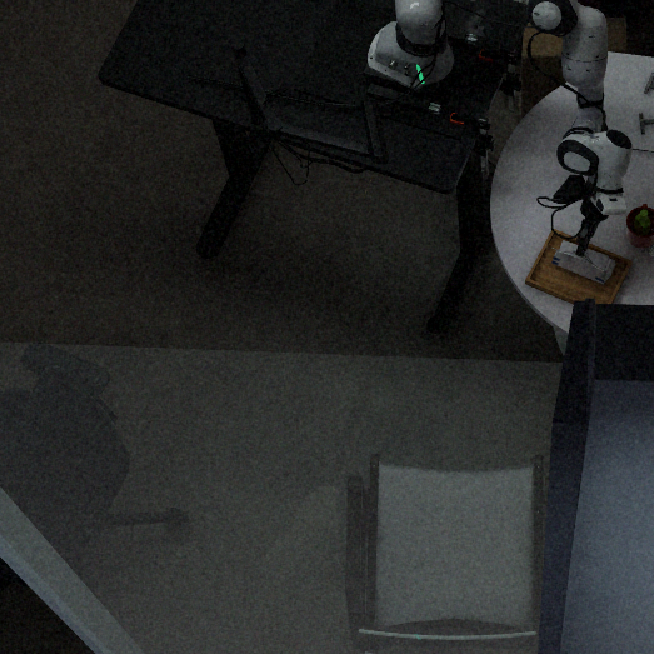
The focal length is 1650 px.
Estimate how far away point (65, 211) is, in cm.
539.6
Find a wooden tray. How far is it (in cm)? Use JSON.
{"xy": [552, 271], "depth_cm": 434.9}
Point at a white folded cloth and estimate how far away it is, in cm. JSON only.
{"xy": [593, 266], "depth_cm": 429.6}
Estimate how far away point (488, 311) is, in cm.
514.5
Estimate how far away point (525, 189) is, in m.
4.462
